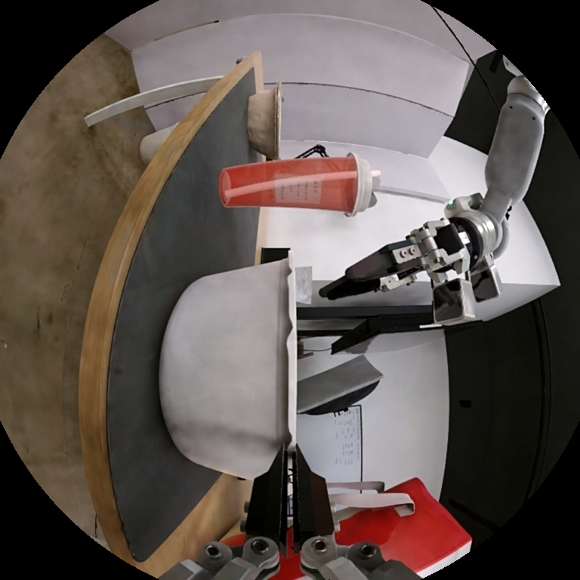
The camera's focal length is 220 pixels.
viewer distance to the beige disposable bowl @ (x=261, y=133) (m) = 0.374
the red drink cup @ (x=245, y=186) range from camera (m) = 0.245
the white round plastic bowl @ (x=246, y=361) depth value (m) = 0.112
